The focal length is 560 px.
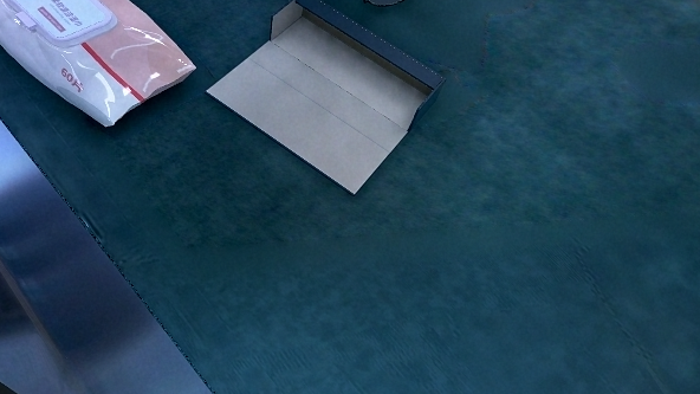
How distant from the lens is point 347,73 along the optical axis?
1.639 feet

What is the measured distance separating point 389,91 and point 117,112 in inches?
8.95

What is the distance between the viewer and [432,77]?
0.479 meters

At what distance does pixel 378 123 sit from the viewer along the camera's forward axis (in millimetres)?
477

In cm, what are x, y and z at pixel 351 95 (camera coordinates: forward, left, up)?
(48.8, -0.2, 8.9)

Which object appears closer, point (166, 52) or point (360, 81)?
point (166, 52)

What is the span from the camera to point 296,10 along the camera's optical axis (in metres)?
0.510

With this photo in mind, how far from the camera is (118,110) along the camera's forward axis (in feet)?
1.356

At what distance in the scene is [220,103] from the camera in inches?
17.96

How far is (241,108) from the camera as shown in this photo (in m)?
0.457

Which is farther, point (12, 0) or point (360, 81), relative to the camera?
point (360, 81)

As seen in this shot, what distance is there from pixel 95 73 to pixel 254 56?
13.6 cm

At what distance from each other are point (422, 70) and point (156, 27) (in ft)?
0.730

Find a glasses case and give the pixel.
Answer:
[298,83]

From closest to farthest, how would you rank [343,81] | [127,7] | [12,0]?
1. [12,0]
2. [127,7]
3. [343,81]

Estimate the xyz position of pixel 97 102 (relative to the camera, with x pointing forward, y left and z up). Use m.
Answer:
(0.410, 0.187, 0.070)

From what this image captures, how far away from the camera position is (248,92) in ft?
1.533

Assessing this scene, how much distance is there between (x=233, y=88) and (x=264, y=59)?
44 mm
